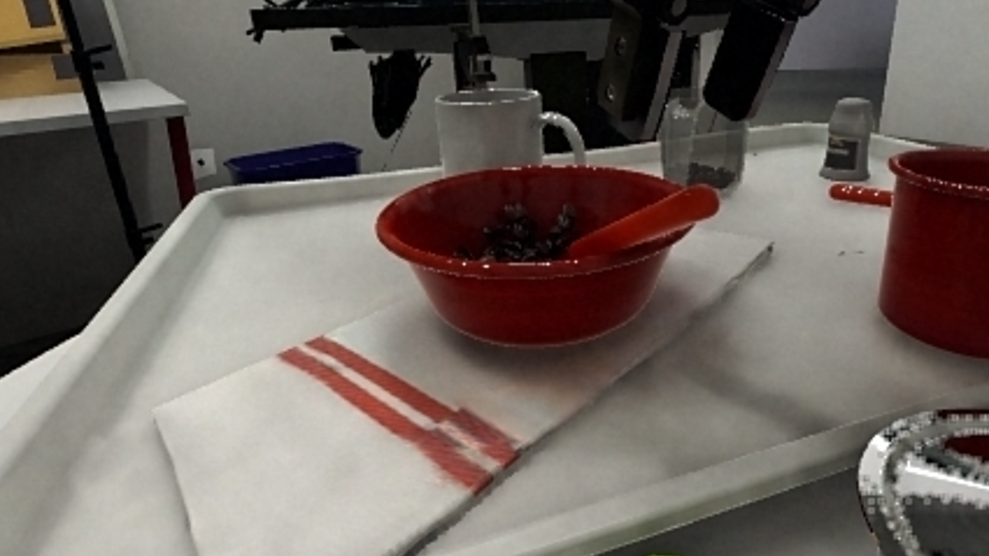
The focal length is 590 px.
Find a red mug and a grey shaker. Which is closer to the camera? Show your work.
Red mug: at (955, 254), depth ~ 25.6 cm
Grey shaker: at (843, 154), depth ~ 53.5 cm
Compare the depths: 25.6 < 53.5
Closer to the camera: red mug
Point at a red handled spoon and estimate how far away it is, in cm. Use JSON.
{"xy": [696, 210], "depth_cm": 19.5}
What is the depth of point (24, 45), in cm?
139.7
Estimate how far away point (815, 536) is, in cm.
18.8
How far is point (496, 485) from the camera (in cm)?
20.7
